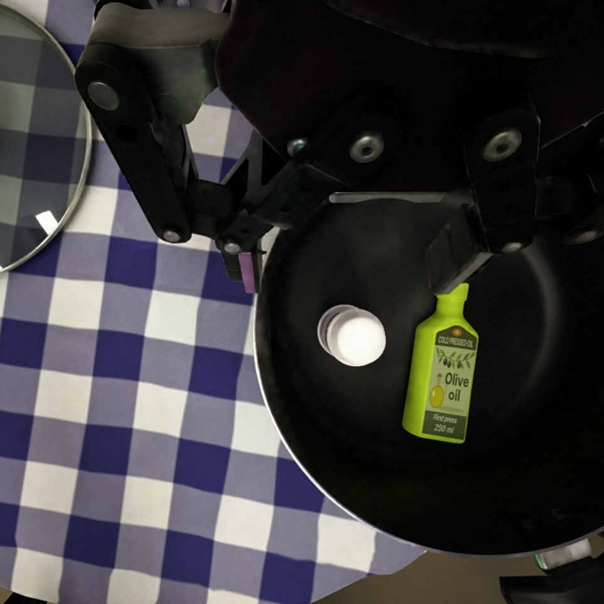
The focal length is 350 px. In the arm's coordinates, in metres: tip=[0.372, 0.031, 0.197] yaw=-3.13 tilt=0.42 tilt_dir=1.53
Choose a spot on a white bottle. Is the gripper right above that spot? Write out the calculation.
White bottle: at (362, 347)
Going straight down, the gripper lands at: (317, 291)
Error right in the image ~ 0.024 m
Error up in the image ~ -0.037 m
Image right, in the arm's axes = (cos(yaw), sin(yaw)) = (cos(-3.13), sin(-3.13)) = (-1.000, -0.012)
Image up, in the arm's axes = (-sin(yaw), cos(yaw)) = (0.012, -1.000)
Move = error right * image right + error up * image up = 0.024 * (-1.000, -0.012) + (-0.037) * (0.012, -1.000) = (-0.024, 0.037) m
Target = tip + move = (0.372, 0.031) + (-0.024, 0.037) = (0.348, 0.068) m
Length of the move = sqrt((-0.024)**2 + 0.037**2) = 0.044 m
Lined up (within 0.02 m)? 0.044 >= 0.02, so no
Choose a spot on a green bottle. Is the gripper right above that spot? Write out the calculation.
Green bottle: at (431, 399)
Going straight down, the gripper lands at: (317, 291)
Error right in the image ~ 0.082 m
Error up in the image ~ -0.079 m
Image right, in the arm's axes = (cos(yaw), sin(yaw)) = (cos(-3.13), sin(-3.13)) = (-1.000, -0.012)
Image up, in the arm's axes = (-sin(yaw), cos(yaw)) = (0.012, -1.000)
Move = error right * image right + error up * image up = 0.082 * (-1.000, -0.012) + (-0.079) * (0.012, -1.000) = (-0.083, 0.078) m
Target = tip + move = (0.372, 0.031) + (-0.083, 0.078) = (0.289, 0.109) m
Length of the move = sqrt((-0.083)**2 + 0.078**2) = 0.114 m
Lined up (within 0.02 m)? 0.114 >= 0.02, so no
